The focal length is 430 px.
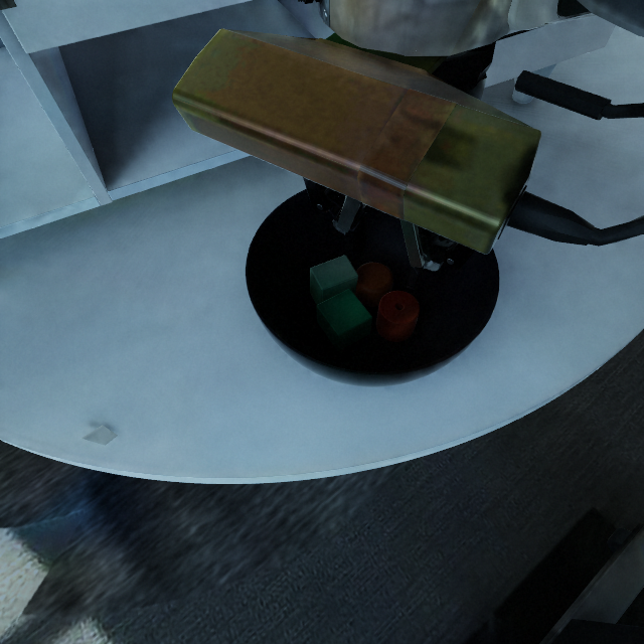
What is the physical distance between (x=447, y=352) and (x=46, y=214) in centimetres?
30.4

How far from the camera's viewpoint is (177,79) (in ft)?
1.31

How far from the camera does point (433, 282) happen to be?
34.8 cm

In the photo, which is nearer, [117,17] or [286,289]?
[117,17]

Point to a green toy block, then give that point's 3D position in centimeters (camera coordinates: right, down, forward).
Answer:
(356, 321), at (2.5, 0.0, 31.3)

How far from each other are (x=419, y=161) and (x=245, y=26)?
1.381 ft

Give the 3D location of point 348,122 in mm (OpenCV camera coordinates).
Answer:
(9, -69, 147)

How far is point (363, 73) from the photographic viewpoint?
153 mm

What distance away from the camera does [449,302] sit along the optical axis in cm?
33.3

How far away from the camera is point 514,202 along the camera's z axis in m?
0.13

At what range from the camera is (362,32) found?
166mm

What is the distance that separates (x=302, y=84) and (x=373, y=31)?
0.04 meters

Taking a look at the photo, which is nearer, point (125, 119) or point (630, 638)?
point (125, 119)

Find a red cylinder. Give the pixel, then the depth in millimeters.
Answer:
(401, 320), 308 millimeters

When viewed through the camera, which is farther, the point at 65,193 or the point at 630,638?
the point at 630,638

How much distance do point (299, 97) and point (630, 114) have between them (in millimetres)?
124

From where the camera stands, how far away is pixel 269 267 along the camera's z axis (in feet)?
1.08

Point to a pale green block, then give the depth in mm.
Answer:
(325,273), 321 mm

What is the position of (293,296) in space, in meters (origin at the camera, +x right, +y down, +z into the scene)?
(-0.023, -0.021, 0.346)

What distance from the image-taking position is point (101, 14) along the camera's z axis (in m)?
0.23
